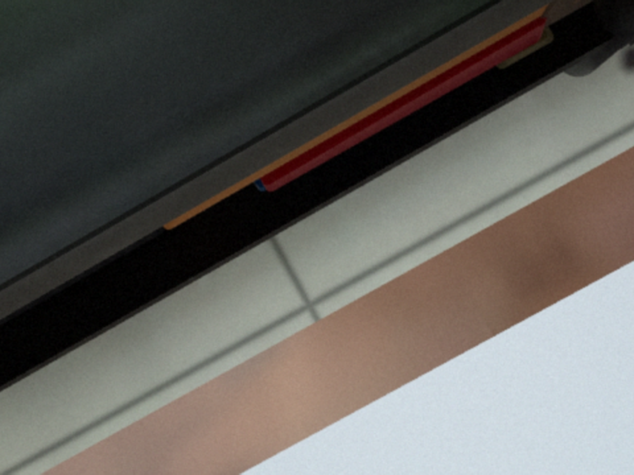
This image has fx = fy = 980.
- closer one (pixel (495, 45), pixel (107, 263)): pixel (495, 45)
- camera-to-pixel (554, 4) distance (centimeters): 49
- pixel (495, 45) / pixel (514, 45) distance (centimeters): 3
